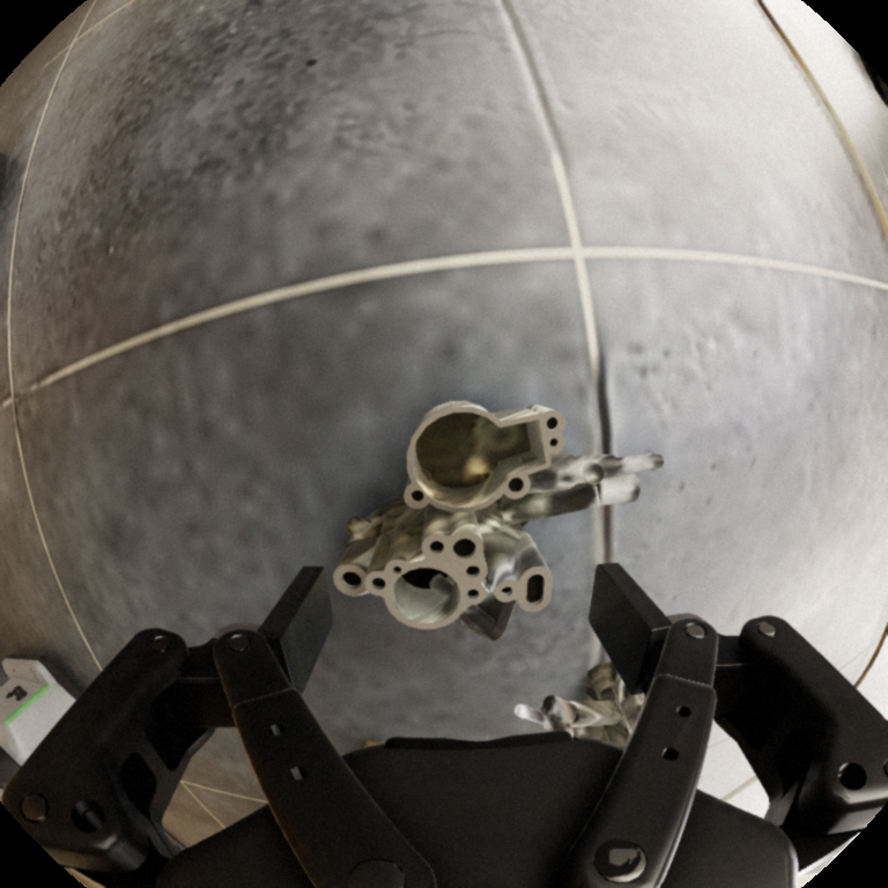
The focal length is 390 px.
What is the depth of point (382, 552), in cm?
13.9
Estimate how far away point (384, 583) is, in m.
0.128
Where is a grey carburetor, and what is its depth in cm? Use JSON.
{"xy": [454, 571], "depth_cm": 12.5}
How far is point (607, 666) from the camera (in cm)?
20.7
